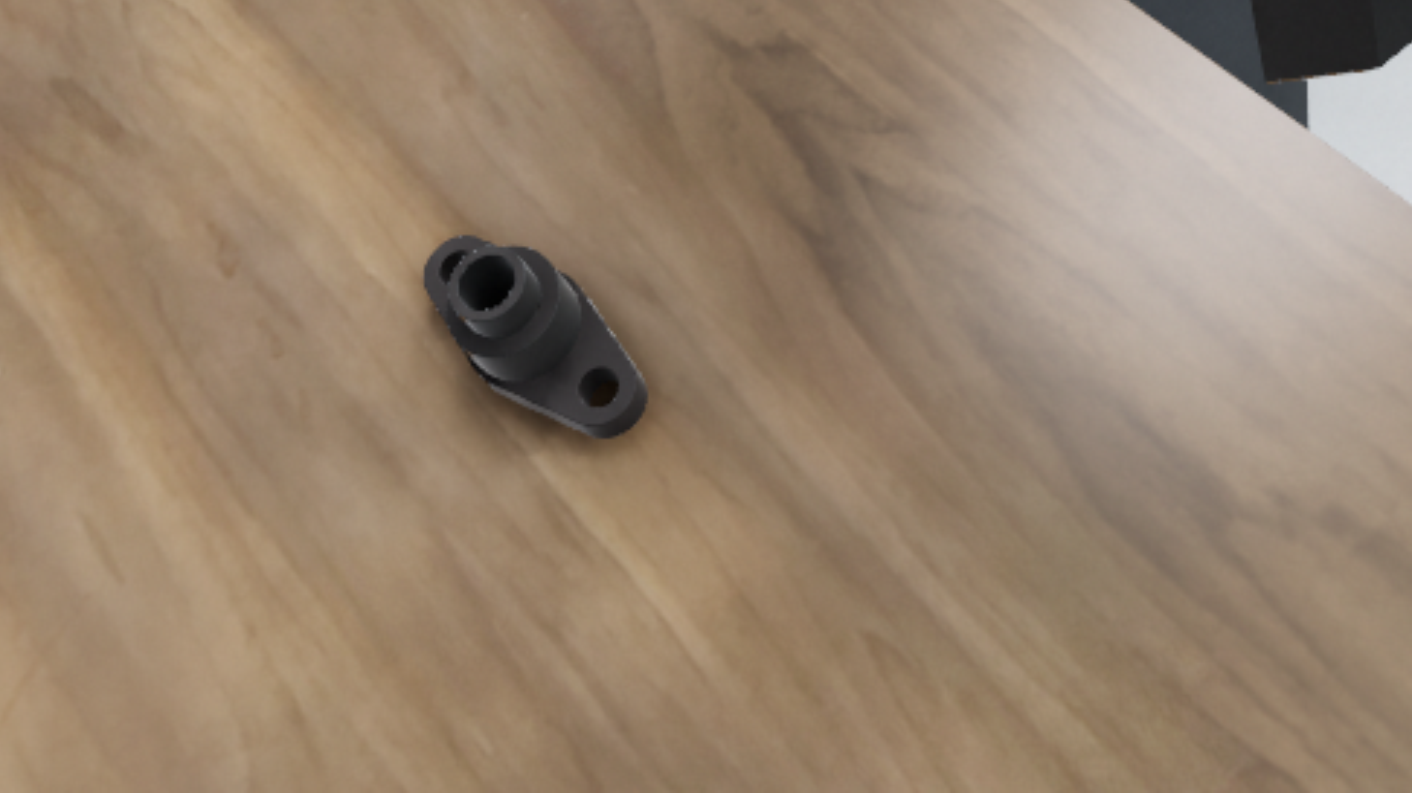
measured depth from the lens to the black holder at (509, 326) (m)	0.636
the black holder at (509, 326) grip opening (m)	0.049
